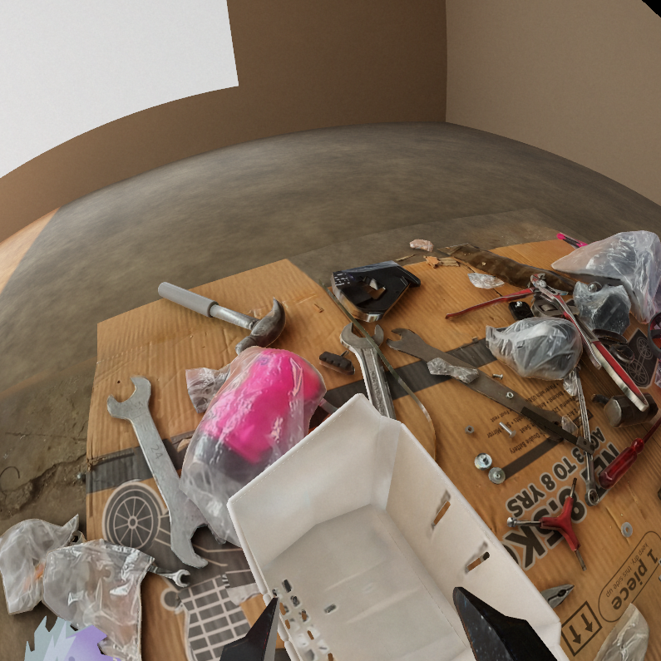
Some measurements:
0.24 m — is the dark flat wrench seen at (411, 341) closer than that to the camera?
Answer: no
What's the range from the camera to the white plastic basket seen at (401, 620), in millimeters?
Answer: That's 182 mm.
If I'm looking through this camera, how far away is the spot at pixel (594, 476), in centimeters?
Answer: It's 27.3 cm away.
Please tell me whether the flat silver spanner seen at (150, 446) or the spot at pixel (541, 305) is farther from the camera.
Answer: It's the spot at pixel (541, 305).
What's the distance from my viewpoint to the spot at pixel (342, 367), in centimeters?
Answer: The depth is 40.2 cm.
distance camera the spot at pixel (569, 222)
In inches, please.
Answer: Roughly 33.0 in from the viewpoint.
